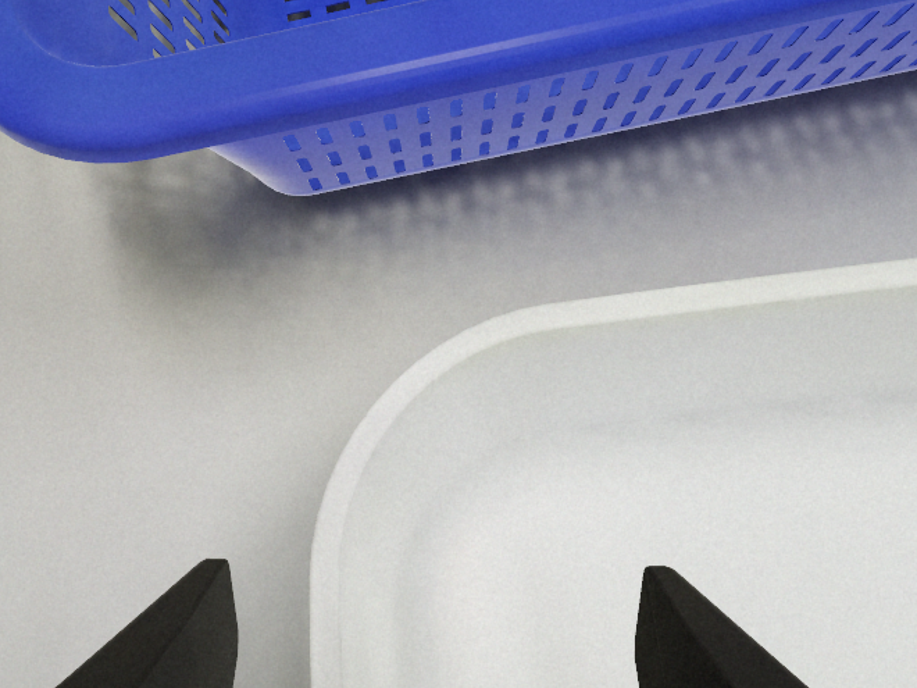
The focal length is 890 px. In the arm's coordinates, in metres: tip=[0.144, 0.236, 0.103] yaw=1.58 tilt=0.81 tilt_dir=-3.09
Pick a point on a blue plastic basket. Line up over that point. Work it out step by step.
Blue plastic basket: pixel (687, 52)
Spot straight below the gripper: (455, 617)
Gap right in the picture ≈ 0.051 m
Gap up in the picture ≈ 0.113 m
Picture right, in the arm's axes = (cos(yaw), sin(yaw)) = (cos(1.58), sin(1.58)) = (-0.009, 1.000)
Picture up, in the arm's axes = (-sin(yaw), cos(yaw)) = (-1.000, -0.009)
Move = gap right * picture right + gap up * picture up = 0.051 * (-0.009, 1.000) + 0.113 * (-1.000, -0.009) = (-0.113, 0.050) m
New position = tip + move = (0.144, 0.236) + (-0.113, 0.050) = (0.031, 0.286) m
Distance to move = sqrt((-0.113)^2 + 0.050^2) = 0.124 m
Lined up before moving (within 0.02 m)? 0.124 >= 0.02, so no
